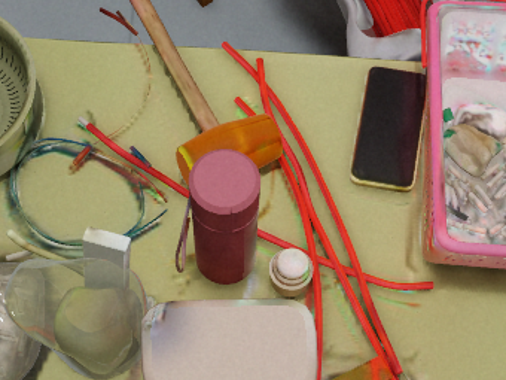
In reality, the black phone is 8 centimetres wide.
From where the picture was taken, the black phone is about 110 centimetres away.
